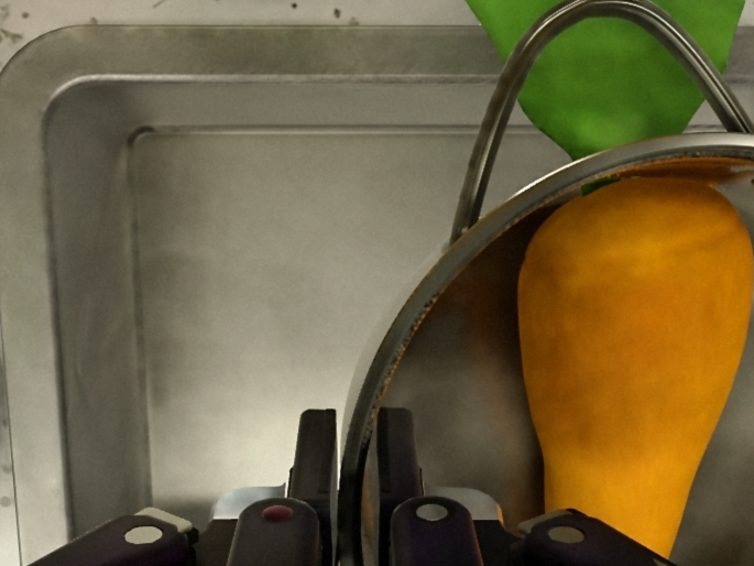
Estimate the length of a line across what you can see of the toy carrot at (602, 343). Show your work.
Physical size ≈ 4.3 cm
Edges: (518, 315), (731, 386)
Size in the image = √((731 - 518)² + (386 - 315)²) = 225 px
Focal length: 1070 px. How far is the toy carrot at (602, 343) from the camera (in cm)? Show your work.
Depth = focal length × physical size / size in the image = 1070 × 4.3 / 225 = 20.4 cm
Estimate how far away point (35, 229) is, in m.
0.280
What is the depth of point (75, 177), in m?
0.297
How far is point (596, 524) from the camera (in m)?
0.153
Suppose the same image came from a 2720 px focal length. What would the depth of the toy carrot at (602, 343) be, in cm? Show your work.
Depth = focal length × physical size / size in the image = 2720 × 4.3 / 225 = 52.0 cm
